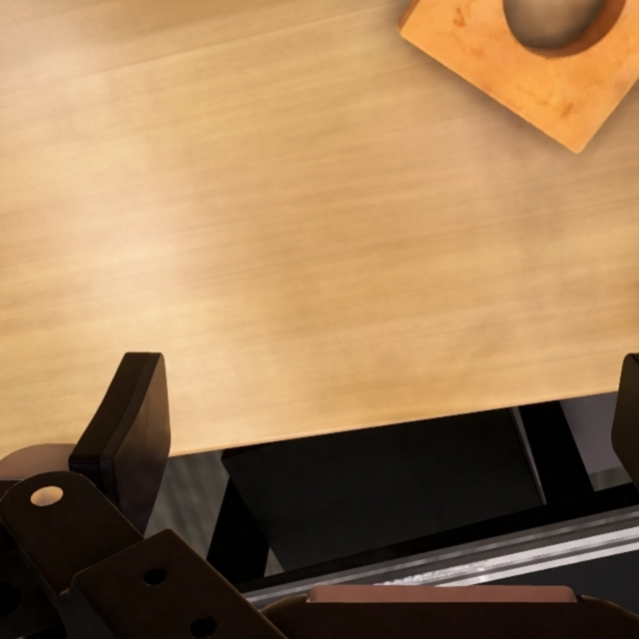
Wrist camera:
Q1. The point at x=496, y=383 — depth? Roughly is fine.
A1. 0.33 meters

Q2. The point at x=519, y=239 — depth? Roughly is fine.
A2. 0.29 meters

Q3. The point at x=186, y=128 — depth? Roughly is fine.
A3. 0.28 meters

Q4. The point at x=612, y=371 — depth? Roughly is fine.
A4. 0.32 meters

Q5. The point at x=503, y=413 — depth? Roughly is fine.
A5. 1.03 meters

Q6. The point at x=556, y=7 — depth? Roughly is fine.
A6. 0.26 meters

